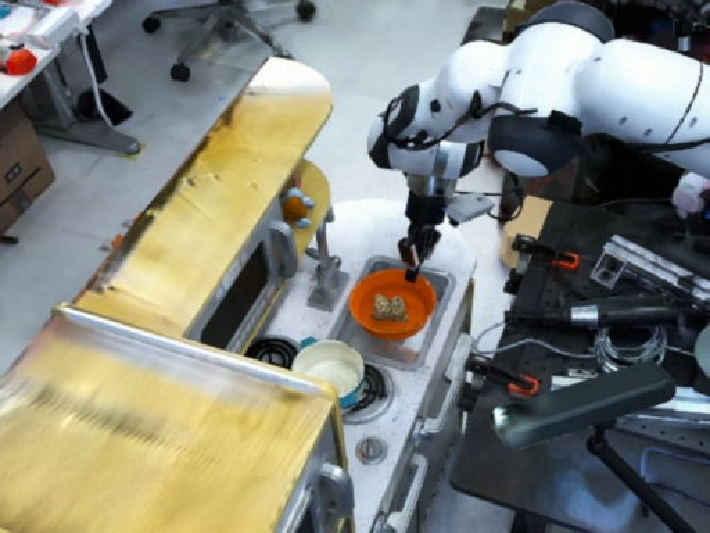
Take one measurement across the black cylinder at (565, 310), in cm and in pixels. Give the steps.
Actual size ≈ 25.3 cm
Opposite edges: (503, 310), (679, 310)
Size in pixels = 679 - 503 = 176 px
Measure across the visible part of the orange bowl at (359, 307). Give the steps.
Actual size ≈ 15.7 cm
Opposite edges: (349, 305), (435, 305)
Size in pixels = 435 - 349 = 86 px
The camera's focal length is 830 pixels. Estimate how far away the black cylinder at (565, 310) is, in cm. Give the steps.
Depth = focal length · actual size / size in pixels = 830 · 25.3 / 176 = 119.3 cm
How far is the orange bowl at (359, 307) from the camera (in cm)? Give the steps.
Depth = focal length · actual size / size in pixels = 830 · 15.7 / 86 = 151.5 cm
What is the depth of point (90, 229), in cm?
261.5
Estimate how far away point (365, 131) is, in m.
2.880
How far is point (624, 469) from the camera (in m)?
0.819
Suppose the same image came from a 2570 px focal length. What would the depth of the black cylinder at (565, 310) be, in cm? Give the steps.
Depth = focal length · actual size / size in pixels = 2570 · 25.3 / 176 = 369.4 cm
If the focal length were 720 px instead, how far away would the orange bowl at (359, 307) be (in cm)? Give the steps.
Depth = focal length · actual size / size in pixels = 720 · 15.7 / 86 = 131.4 cm
